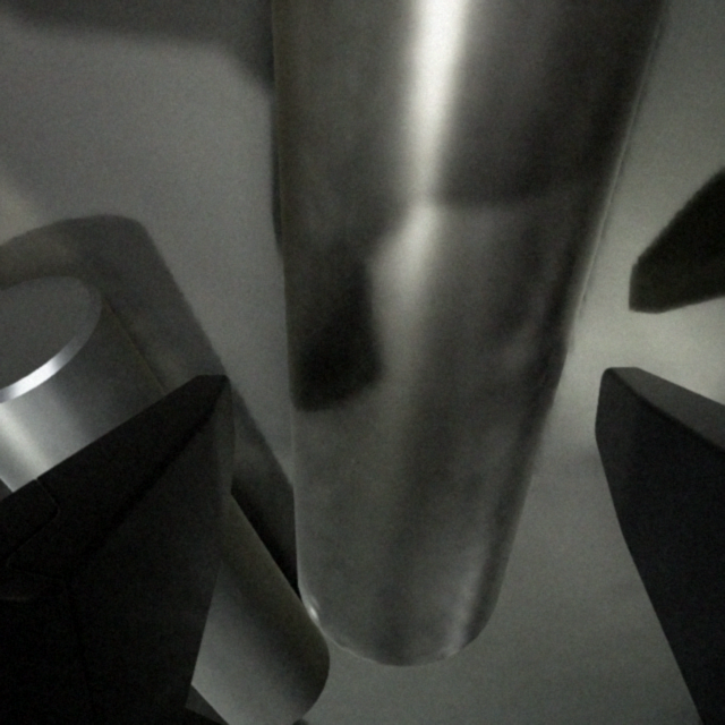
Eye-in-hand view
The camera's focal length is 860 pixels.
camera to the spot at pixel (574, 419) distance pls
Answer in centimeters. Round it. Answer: Around 14 cm.
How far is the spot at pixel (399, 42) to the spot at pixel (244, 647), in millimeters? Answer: I'd say 122 mm.
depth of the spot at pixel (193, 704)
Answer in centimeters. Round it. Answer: About 24 cm.
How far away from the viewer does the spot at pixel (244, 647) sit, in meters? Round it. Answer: The camera is 0.16 m from the spot at pixel (244, 647).
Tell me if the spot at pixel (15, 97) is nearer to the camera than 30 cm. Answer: yes
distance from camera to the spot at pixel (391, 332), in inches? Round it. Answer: Roughly 3 in.
